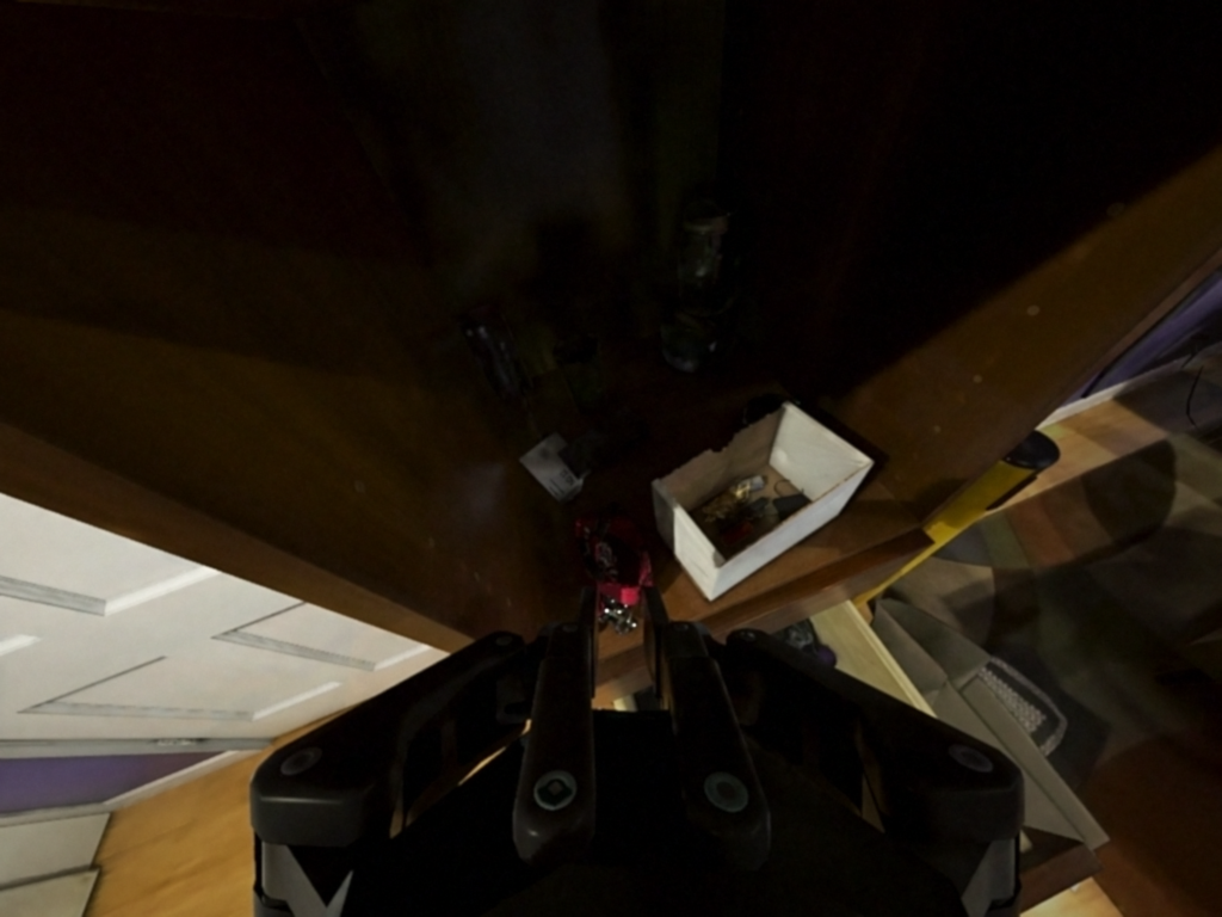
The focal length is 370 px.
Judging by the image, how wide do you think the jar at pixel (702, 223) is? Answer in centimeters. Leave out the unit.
6.7
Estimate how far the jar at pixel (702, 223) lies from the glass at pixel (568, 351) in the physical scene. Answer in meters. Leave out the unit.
0.190
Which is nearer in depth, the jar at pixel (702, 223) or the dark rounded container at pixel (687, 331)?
jar
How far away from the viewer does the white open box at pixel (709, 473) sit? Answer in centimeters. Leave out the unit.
32.9
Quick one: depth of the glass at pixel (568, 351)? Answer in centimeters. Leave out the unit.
43.4
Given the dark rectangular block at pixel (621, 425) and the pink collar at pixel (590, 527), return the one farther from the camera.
dark rectangular block
